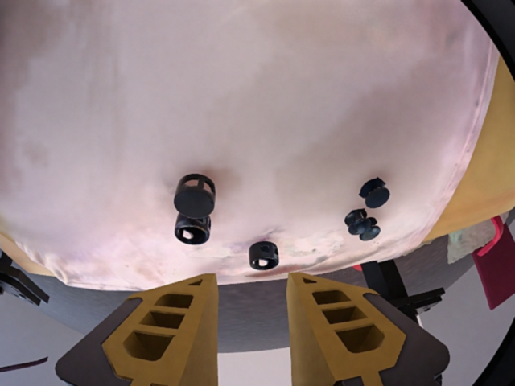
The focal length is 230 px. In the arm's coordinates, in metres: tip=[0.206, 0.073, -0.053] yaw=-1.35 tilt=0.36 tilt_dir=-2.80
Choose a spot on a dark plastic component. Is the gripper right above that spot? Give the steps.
Dark plastic component: at (376, 199)
Going straight down, the gripper lands at: (248, 224)
Gap right in the picture ≈ 0.058 m
Gap up in the picture ≈ 0.024 m
Picture right, in the arm's axes = (cos(yaw), sin(yaw)) = (cos(-1.35), sin(-1.35)) = (0.219, -0.976)
Picture up, in the arm's axes = (-sin(yaw), cos(yaw)) = (0.976, 0.219)
Move = gap right × picture right + gap up × picture up = 0.058 × (0.219, -0.976) + 0.024 × (0.976, 0.219) = (0.036, -0.051) m
Target = tip + move = (0.206, 0.073) + (0.036, -0.051) = (0.242, 0.022) m
Distance to move = √(0.036² + (-0.051)²) = 0.062 m
Lined up (within 0.02 m)? 0.062 ≥ 0.02, so no
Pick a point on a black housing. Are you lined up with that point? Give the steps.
Black housing: at (196, 206)
Going straight down, the gripper lands at: (248, 224)
Gap right in the picture ≈ -0.021 m
Gap up in the picture ≈ 0.026 m
Picture right, in the arm's axes = (cos(yaw), sin(yaw)) = (cos(-1.35), sin(-1.35)) = (0.219, -0.976)
Picture up, in the arm's axes = (-sin(yaw), cos(yaw)) = (0.976, 0.219)
Move = gap right × picture right + gap up × picture up = -0.021 × (0.219, -0.976) + 0.026 × (0.976, 0.219) = (0.021, 0.026) m
Target = tip + move = (0.206, 0.073) + (0.021, 0.026) = (0.227, 0.099) m
Distance to move = √(0.021² + 0.026²) = 0.033 m
Lined up (within 0.02 m)? 0.033 ≥ 0.02, so no
